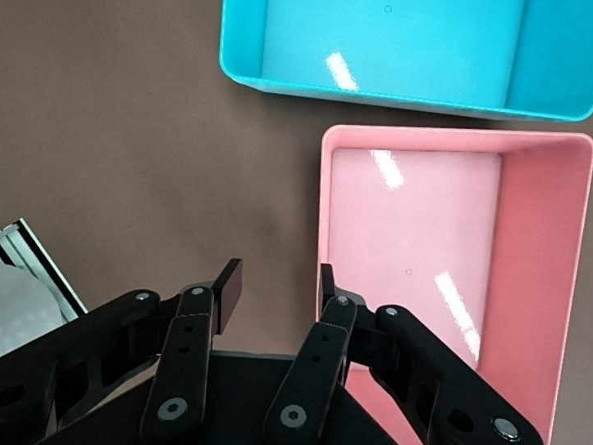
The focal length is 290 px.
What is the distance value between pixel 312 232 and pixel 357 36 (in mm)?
236

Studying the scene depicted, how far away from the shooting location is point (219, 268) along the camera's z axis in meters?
0.387

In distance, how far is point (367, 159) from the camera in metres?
0.342

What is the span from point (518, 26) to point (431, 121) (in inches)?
5.54

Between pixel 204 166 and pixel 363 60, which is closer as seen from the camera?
pixel 363 60

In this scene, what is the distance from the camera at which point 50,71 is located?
0.344 m

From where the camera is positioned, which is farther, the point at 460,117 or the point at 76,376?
the point at 460,117

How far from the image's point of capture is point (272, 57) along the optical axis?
0.322 metres

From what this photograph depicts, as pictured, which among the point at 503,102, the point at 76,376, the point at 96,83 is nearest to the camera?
the point at 76,376

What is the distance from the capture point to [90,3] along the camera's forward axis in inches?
12.78

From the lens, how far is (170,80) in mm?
338

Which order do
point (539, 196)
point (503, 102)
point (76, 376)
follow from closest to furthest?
point (76, 376) < point (539, 196) < point (503, 102)

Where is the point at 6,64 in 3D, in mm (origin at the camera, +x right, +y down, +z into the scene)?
(-331, -184, 345)

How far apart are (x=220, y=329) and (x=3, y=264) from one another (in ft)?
1.282

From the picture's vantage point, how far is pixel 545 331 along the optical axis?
29.1 cm

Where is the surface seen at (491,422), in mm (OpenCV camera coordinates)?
(46, 47, 70)

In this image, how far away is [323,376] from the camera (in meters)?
0.077

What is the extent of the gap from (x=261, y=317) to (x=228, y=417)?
1.103 ft

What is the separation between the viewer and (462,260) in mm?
363

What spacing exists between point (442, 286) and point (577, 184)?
0.184m

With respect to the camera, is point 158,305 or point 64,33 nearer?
point 158,305

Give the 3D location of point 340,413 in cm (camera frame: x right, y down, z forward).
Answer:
(1.1, 4.5, 7.4)

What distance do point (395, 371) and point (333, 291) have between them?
0.123 ft
